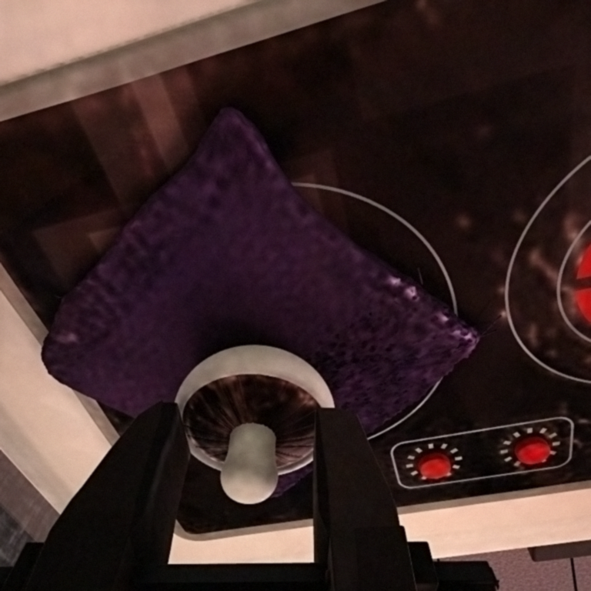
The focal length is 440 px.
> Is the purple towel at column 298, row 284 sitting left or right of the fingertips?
Right.
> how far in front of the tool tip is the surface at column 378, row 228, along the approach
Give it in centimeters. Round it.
About 3 centimeters.
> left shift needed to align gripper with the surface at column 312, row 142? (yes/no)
No.
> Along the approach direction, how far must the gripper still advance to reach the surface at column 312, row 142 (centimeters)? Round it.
About 3 centimeters.
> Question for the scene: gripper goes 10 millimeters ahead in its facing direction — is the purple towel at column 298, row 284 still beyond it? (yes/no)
Yes.
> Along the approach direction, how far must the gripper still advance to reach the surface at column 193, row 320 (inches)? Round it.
About 1 inch.
